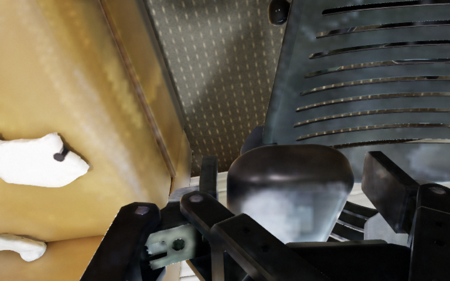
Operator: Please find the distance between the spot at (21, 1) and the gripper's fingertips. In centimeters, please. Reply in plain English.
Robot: Straight-line range from the fingertips to the spot at (21, 1): 37.9 cm.
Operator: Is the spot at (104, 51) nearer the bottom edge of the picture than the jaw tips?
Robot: No.
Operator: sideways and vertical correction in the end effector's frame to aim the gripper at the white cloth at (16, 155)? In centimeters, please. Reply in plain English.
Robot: To line the gripper up with the white cloth at (16, 155) in its own frame, it should move 31.6 cm to the left and 11.3 cm down.
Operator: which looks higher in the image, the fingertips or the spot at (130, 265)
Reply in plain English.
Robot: The fingertips are higher in the image.
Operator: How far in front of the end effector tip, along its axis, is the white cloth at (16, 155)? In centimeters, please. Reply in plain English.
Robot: To be level with the white cloth at (16, 155), the gripper must still advance 27.4 cm.
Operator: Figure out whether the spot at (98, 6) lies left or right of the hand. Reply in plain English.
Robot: To center on the spot at (98, 6), the arm must translate left.
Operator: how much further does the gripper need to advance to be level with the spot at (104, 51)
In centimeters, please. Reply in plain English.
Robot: Depth-wise, along the approach, the spot at (104, 51) lies in front of the fingers by 35.7 cm.
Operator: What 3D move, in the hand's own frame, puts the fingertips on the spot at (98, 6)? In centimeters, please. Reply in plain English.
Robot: Using the gripper's own axes, the move from the fingertips to the spot at (98, 6) is 21.2 cm to the left, 8.0 cm up and 38.3 cm forward.
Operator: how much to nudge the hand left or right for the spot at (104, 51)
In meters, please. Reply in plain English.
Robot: Laterally, the spot at (104, 51) lies away from the gripper tips by 0.204 m to the left.
